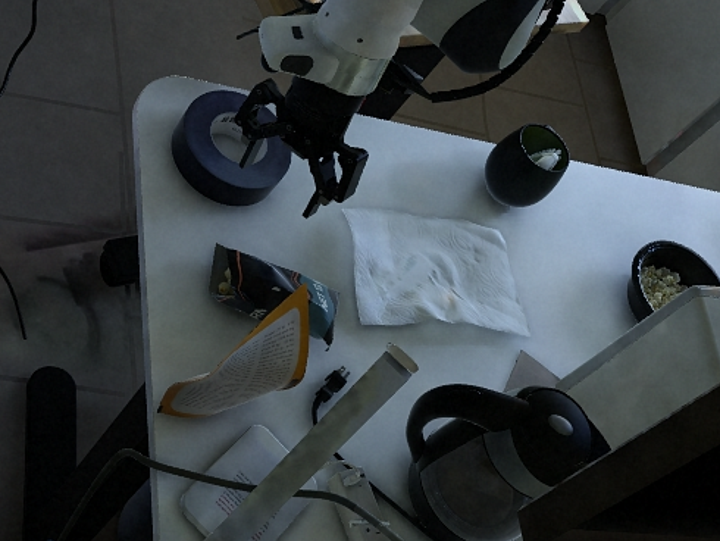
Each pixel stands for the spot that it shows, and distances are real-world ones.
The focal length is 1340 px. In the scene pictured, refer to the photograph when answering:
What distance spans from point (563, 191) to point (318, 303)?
59.3 cm

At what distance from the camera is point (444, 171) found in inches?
77.80

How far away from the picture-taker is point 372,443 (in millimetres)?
1672

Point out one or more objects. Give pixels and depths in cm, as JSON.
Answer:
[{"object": "black snack packet", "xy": [254, 299], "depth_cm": 163.2}, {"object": "black mug", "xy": [506, 185], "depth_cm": 194.1}, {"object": "desk lamp", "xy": [265, 459], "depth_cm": 157.0}, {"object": "dried mango bag", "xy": [278, 356], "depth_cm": 149.5}, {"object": "glass electric kettle", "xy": [542, 440], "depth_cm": 151.0}, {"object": "white paper towel", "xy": [469, 275], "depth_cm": 189.3}]

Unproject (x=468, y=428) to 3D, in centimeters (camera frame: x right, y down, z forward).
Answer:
(12.5, 18.3, 156.0)

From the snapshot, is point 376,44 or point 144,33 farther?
point 144,33

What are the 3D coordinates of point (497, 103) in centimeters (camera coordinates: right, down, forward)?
(33.7, -41.0, 329.9)

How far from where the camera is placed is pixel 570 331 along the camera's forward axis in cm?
193.8

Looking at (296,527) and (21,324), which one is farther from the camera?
(21,324)

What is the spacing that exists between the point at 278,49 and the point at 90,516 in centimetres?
94.9

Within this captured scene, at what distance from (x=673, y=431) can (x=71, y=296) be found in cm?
167.1

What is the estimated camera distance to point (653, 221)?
7.057 feet

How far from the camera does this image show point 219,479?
1.464 m

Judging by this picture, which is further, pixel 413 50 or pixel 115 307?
pixel 115 307

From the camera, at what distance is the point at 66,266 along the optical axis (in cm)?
247.3

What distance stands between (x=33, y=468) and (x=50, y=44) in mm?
934

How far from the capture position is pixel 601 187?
6.992ft

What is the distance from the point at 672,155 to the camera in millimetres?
3271
